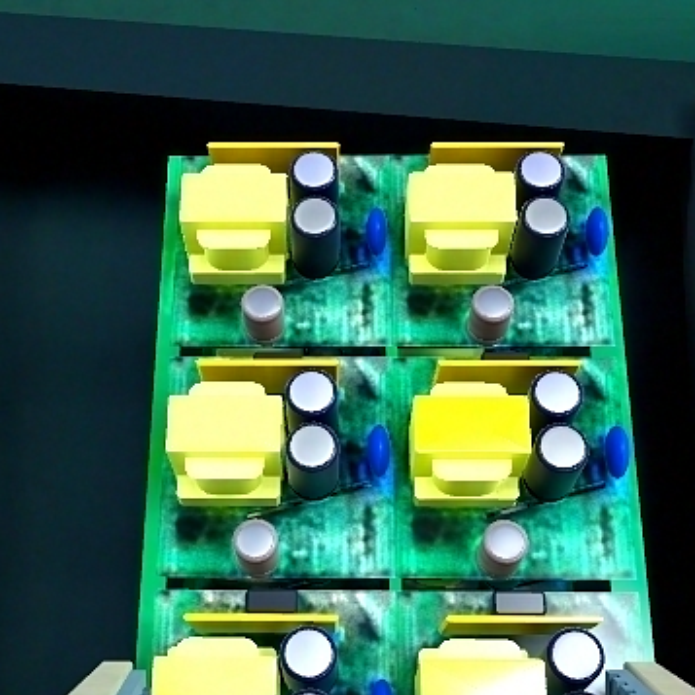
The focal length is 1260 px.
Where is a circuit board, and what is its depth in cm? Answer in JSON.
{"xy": [442, 437], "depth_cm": 18.4}
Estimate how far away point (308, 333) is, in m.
0.21
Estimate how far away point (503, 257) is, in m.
0.21
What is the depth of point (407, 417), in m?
0.20
